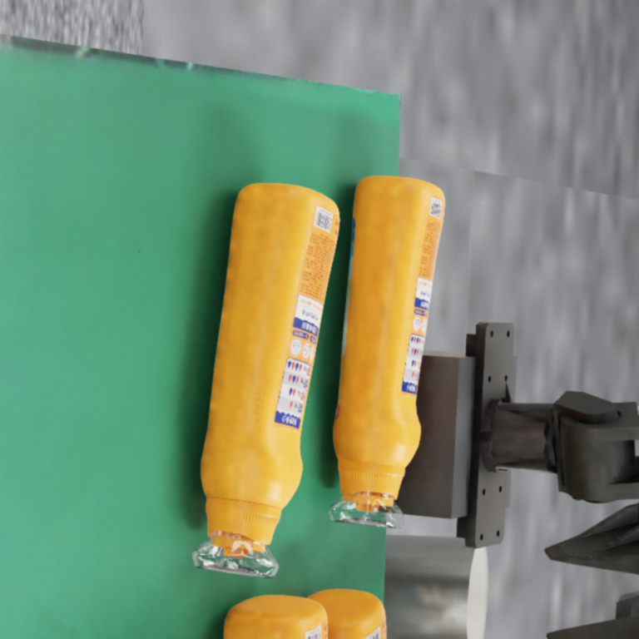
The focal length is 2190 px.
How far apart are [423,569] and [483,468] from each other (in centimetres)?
20.7

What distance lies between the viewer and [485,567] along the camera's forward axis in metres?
2.18

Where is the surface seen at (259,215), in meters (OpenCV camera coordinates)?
(-0.045, -0.078, 1.642)

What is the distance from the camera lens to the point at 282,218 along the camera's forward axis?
5.358 feet

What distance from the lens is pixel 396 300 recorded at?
5.958 ft

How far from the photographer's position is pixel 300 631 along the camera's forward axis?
5.453ft

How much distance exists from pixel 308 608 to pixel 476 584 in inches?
18.56

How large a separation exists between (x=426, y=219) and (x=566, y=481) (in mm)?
262

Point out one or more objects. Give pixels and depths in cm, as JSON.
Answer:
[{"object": "orange bottle", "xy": [281, 222], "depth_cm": 163.3}]

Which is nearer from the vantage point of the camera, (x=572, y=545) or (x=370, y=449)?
(x=572, y=545)

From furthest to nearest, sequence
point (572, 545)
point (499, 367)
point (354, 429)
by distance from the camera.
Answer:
point (499, 367), point (354, 429), point (572, 545)

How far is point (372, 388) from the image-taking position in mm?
1812

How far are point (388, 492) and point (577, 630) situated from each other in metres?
0.25

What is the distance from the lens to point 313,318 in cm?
165.4

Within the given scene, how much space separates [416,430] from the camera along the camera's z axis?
1.84m

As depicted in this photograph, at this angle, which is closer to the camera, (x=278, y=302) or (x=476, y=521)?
(x=278, y=302)

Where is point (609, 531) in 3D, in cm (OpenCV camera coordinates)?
(21.3, 15.5, 160.5)

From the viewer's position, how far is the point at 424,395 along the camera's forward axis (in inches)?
75.03
